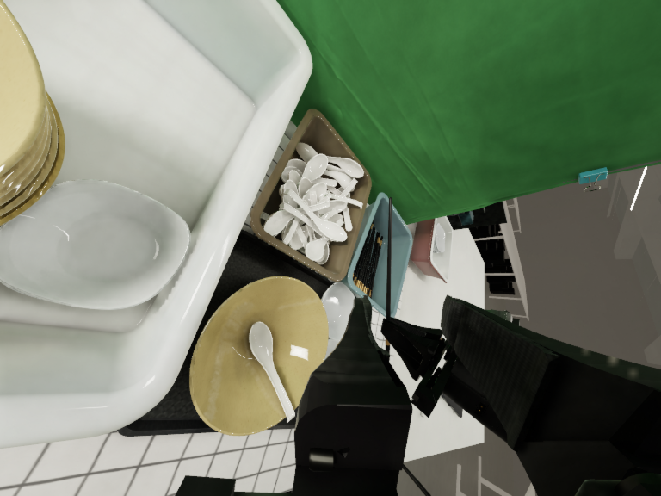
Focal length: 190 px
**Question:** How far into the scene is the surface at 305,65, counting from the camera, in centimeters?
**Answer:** 30.1 cm

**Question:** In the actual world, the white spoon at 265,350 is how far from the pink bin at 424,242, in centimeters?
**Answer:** 70.8 cm

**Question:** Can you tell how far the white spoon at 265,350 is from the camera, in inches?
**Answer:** 13.7 in

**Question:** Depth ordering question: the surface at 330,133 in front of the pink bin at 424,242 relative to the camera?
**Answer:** Yep

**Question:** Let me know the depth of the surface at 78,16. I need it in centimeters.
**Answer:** 23.9 cm

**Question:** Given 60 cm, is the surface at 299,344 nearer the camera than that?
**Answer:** Yep

